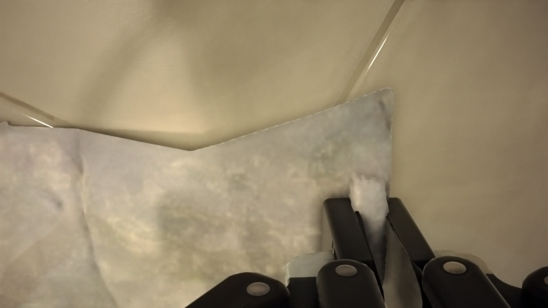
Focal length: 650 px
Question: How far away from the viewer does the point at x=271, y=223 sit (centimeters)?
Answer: 18.0 cm

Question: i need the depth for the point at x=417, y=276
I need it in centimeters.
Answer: 13.5 cm

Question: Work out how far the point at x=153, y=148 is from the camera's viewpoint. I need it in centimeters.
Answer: 18.8 cm

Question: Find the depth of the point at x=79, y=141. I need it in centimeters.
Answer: 19.7 cm

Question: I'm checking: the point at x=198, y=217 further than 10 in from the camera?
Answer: no

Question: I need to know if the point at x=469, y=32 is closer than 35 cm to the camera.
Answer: yes

